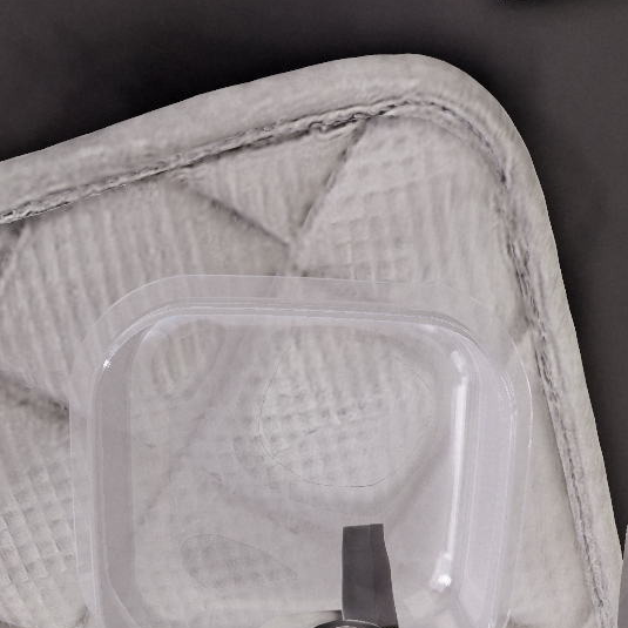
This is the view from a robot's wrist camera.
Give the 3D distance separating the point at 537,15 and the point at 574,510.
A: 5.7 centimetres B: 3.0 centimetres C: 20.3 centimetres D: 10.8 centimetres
D: 10.8 centimetres
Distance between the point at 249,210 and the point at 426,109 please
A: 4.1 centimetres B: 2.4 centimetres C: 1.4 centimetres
A: 4.1 centimetres
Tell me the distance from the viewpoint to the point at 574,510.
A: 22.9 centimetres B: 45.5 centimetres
A: 22.9 centimetres
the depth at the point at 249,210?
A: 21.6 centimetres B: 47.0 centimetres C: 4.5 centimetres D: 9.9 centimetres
A: 21.6 centimetres
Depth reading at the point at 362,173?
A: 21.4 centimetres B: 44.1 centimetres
A: 21.4 centimetres
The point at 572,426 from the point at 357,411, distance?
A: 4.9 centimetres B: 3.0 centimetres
A: 4.9 centimetres
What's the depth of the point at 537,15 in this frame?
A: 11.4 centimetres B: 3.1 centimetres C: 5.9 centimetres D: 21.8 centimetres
D: 21.8 centimetres
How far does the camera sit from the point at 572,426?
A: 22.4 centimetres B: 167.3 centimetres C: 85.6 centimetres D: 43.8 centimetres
A: 22.4 centimetres
